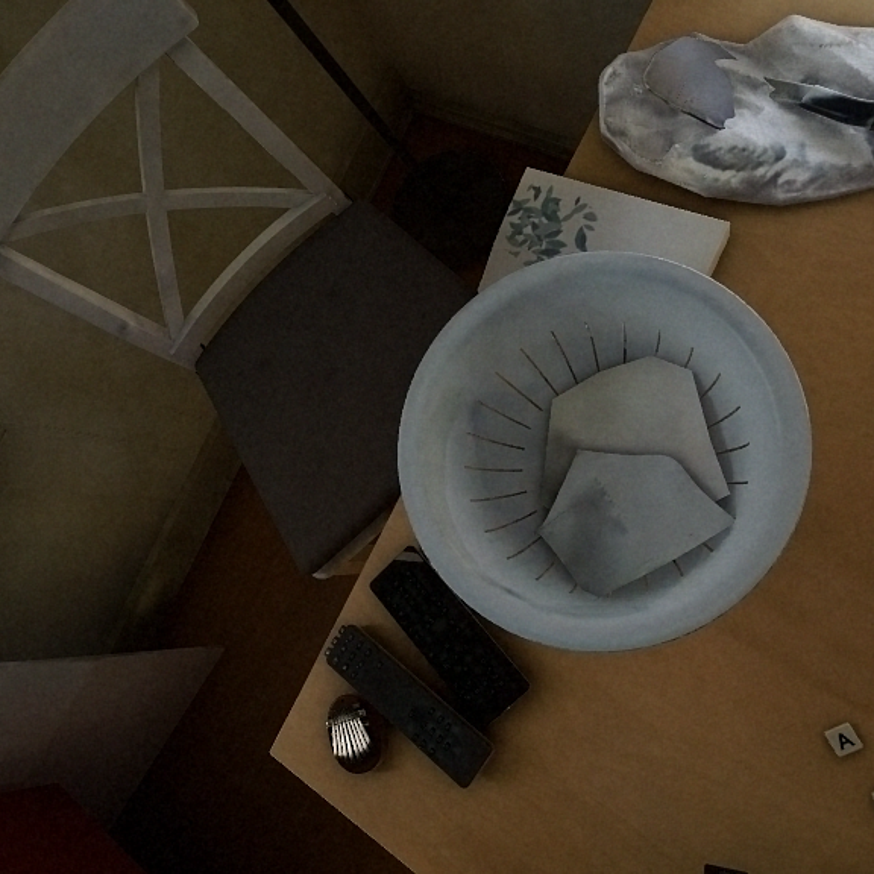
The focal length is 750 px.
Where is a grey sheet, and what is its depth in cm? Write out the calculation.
Pixel: (630, 437)
Endpoints: (540, 503), (713, 448)
Apparent size = sqrt((713 - 540)^2 + (503 - 448)^2) = 182 px
Real size ≈ 14.3 cm
Depth = focal length * real size / apparent size = 750 * 14.3 / 182 = 58.9 cm
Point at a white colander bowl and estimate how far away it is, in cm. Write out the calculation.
Pixel: (533, 612)
Endpoints: (397, 451), (811, 451)
Apparent size = 811 - 397 = 414 px
Real size ≈ 26.4 cm
Depth = focal length * real size / apparent size = 750 * 26.4 / 414 = 47.8 cm
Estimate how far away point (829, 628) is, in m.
0.561
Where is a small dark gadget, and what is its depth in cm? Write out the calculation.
Pixel: (361, 733)
Endpoints: (344, 695), (369, 770)
Apparent size = sqrt((369 - 344)^2 + (770 - 695)^2) = 79 px
Real size ≈ 6.8 cm
Depth = focal length * real size / apparent size = 750 * 6.8 / 79 = 64.6 cm
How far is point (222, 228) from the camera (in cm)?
133.3
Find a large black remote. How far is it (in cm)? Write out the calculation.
Pixel: (477, 689)
Endpoints: (388, 565), (508, 708)
Apparent size = sqrt((508 - 388)^2 + (708 - 565)^2) = 187 px
Real size ≈ 15.8 cm
Depth = focal length * real size / apparent size = 750 * 15.8 / 187 = 63.4 cm
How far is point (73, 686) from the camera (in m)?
1.302
